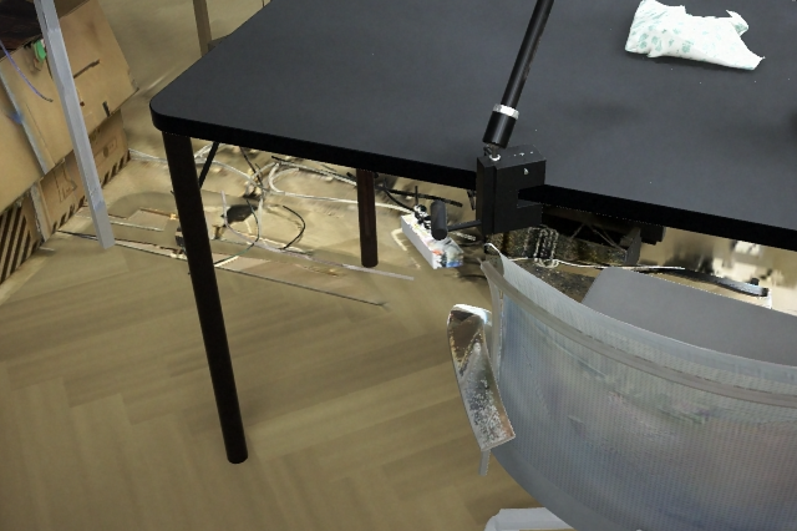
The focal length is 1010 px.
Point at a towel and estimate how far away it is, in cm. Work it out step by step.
Pixel: (663, 24)
Edge pixels: (631, 25), (742, 41)
Size in pixels = sqrt((742 - 631)^2 + (41 - 25)^2) = 112 px
Physical size: about 16.5 cm
Depth = focal length * physical size / size in pixels = 1010 * 16.5 / 112 = 148.8 cm
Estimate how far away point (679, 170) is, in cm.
127.6
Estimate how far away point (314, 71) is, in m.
1.51
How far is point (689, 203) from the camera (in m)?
1.22
